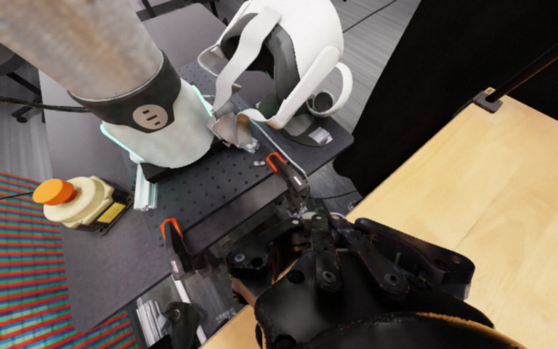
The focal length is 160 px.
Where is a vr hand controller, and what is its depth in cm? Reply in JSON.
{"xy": [321, 106], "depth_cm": 33.5}
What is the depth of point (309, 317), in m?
0.06
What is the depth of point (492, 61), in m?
0.41
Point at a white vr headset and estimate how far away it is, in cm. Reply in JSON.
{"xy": [259, 29], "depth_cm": 21.1}
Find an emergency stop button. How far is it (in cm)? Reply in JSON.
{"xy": [83, 209], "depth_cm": 26.2}
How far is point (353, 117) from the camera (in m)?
1.50
